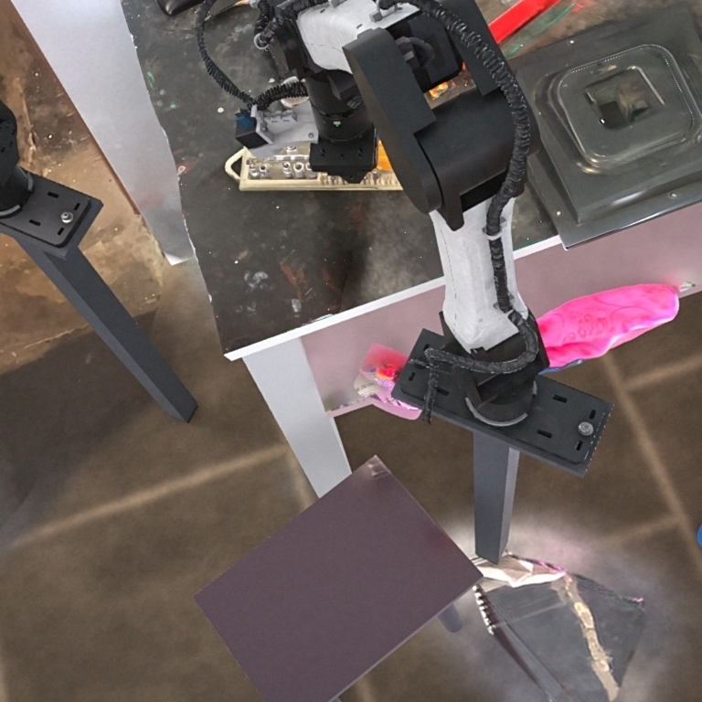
In the comparison between the spot at (556, 127) and the spot at (360, 510), the closer to the camera is the spot at (556, 127).
In the comparison between the stool near (311, 649) and the spot at (462, 6), the closer to the camera is the spot at (462, 6).
In the comparison between the spot at (556, 135) and the spot at (494, 164), the closer to the camera is the spot at (494, 164).
In the comparison between the spot at (470, 568) and the spot at (327, 93), the closer to the camera is the spot at (327, 93).
The segment joining the spot at (494, 164) and the stool near (311, 649) has a length of 75.3 cm.
A string stretched from the spot at (556, 135) to the spot at (360, 510) would measure 52.5 cm.
